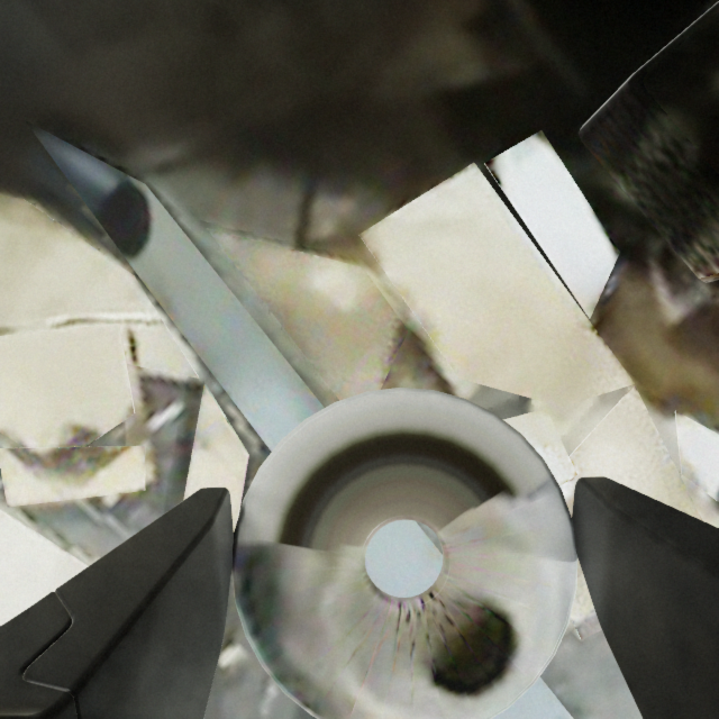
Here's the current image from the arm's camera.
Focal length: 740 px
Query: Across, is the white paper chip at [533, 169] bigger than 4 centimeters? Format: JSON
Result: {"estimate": false}
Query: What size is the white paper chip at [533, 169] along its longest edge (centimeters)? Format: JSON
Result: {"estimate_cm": 4.5}
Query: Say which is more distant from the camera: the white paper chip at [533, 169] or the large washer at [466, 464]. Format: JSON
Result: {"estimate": "white paper chip"}
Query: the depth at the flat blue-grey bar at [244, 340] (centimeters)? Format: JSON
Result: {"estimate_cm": 20.2}
